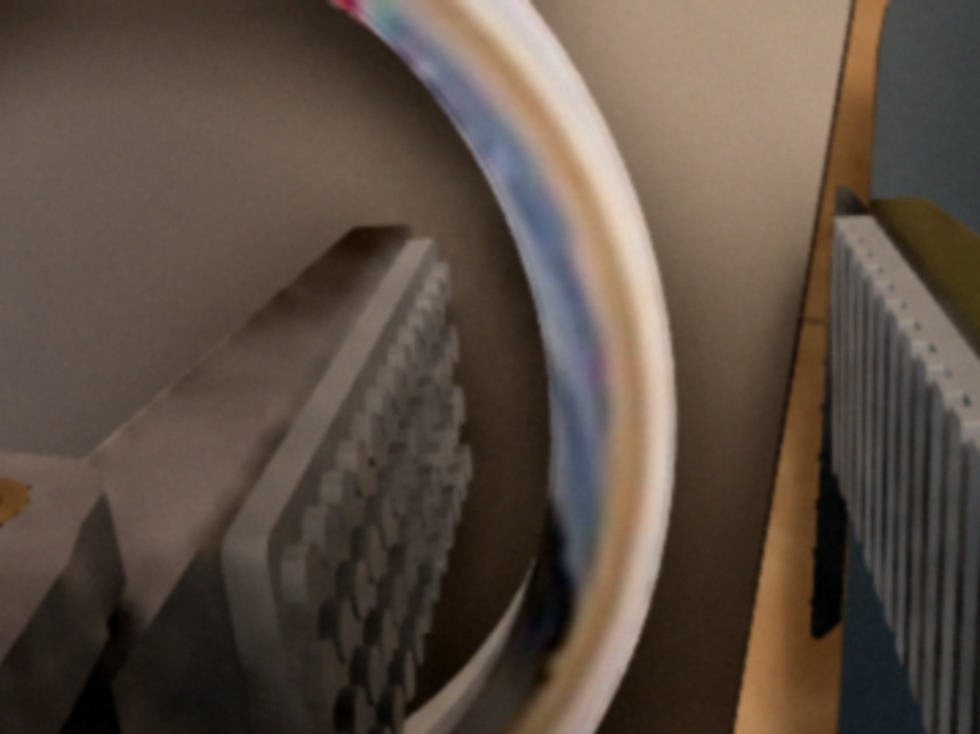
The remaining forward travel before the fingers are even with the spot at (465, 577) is 0.9 centimeters.
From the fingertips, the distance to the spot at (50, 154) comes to 5.8 centimeters.
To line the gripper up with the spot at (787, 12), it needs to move 1.3 centimeters to the right.
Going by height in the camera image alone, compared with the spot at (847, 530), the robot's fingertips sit higher.
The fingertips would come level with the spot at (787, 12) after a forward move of 2.0 centimeters.
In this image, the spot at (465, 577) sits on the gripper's left.
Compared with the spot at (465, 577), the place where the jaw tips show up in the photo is higher.
